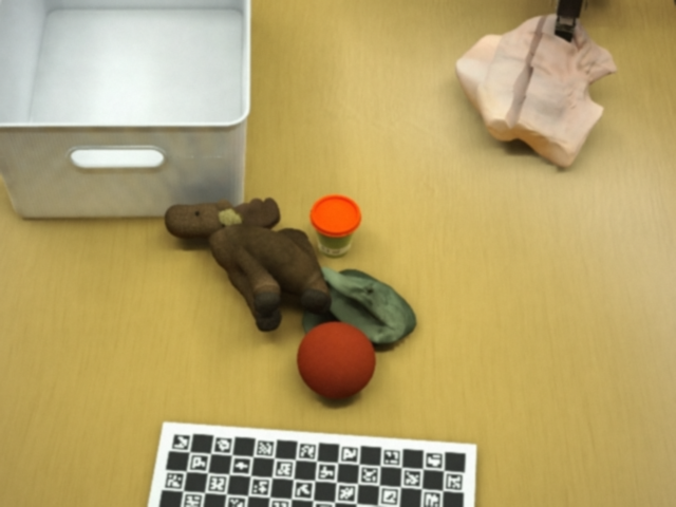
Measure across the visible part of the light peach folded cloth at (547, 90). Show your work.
True size ≈ 17.1 cm
Edges: (493, 34), (588, 133)
Apparent size = √((588 - 493)² + (133 - 34)²) = 137 px
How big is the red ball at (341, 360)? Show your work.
True size ≈ 7.9 cm
Edges: (297, 360), (375, 360)
Apparent size = 375 - 297 = 78 px
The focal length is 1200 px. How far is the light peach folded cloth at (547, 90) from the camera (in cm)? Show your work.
Depth = focal length · true size / apparent size = 1200 · 17.1 / 137 = 149.8 cm
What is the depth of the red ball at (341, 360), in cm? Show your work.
Depth = focal length · true size / apparent size = 1200 · 7.9 / 78 = 121.5 cm
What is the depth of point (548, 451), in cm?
120.5
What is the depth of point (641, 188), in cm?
142.9
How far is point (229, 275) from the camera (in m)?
1.287
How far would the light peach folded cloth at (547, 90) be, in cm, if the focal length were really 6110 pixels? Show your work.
Depth = focal length · true size / apparent size = 6110 · 17.1 / 137 = 762.6 cm
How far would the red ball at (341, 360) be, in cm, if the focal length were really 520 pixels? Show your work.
Depth = focal length · true size / apparent size = 520 · 7.9 / 78 = 52.7 cm
